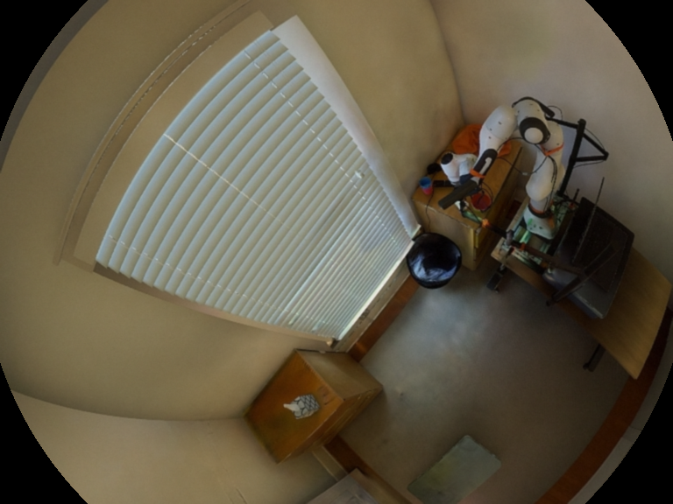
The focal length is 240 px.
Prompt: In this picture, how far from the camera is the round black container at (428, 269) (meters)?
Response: The camera is separated from the round black container at (428, 269) by 1.622 metres.

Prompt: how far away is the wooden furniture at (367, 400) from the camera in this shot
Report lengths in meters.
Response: From where the picture was taken, the wooden furniture at (367, 400) is about 1.623 metres away.

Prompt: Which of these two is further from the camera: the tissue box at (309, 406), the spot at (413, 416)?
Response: Ranking the tissue box at (309, 406) and the spot at (413, 416) by depth, the farther comes out as the spot at (413, 416).

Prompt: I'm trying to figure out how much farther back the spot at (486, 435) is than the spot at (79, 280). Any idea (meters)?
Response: From the viewpoint, the spot at (486, 435) is farther than the spot at (79, 280) by approximately 0.715 metres.

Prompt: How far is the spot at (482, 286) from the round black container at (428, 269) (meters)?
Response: The straight-line distance between the spot at (482, 286) and the round black container at (428, 269) is 0.572 metres.

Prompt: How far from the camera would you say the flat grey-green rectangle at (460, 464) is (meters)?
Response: The distance between the lens and the flat grey-green rectangle at (460, 464) is 1.119 metres.

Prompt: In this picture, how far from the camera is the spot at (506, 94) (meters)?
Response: The camera's distance to the spot at (506, 94) comes out to 1.053 metres.

